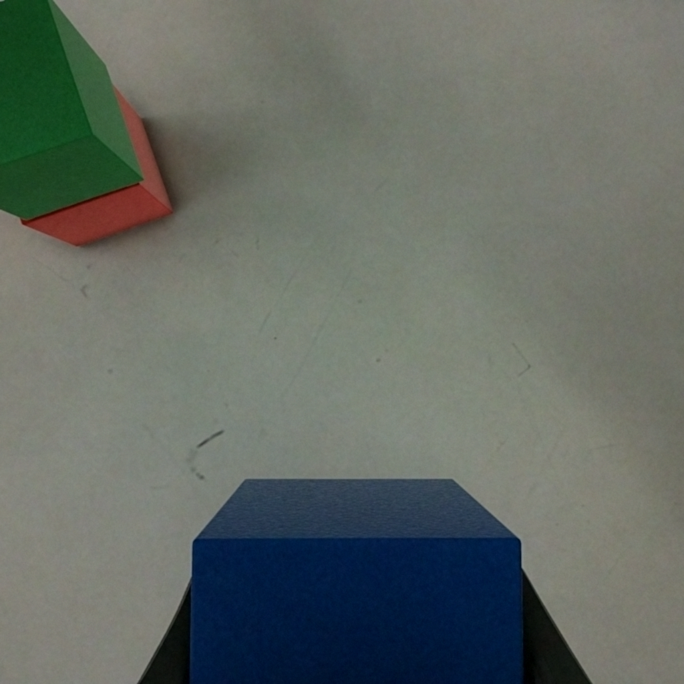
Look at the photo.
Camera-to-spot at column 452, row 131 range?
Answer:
283 millimeters.
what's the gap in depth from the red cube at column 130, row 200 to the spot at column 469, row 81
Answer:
39 millimeters.
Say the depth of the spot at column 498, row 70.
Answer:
284 millimeters.
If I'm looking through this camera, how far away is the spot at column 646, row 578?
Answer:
281 millimeters.
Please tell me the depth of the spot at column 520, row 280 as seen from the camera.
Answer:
283 millimeters.
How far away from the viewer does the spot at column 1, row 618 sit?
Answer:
277 millimeters.
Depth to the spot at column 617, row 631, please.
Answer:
280 millimeters.
